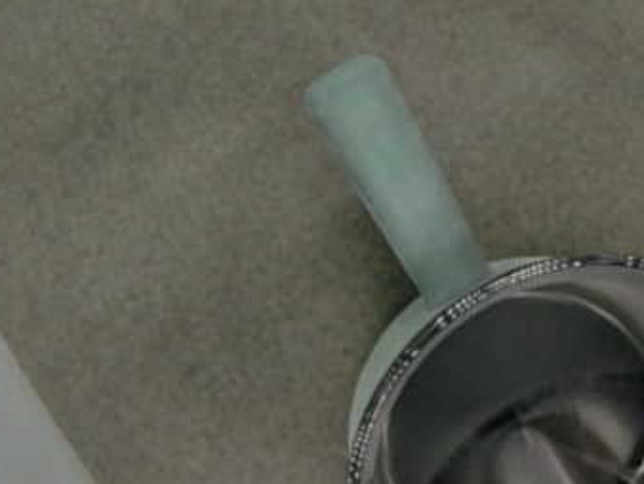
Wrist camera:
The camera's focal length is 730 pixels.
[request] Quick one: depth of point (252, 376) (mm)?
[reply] ~325 millimeters
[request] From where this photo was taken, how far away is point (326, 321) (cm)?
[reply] ~32.4 centimeters
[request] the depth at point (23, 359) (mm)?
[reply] ~328 millimeters
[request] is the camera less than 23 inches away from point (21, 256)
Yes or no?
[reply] Yes
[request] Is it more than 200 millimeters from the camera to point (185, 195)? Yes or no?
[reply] Yes
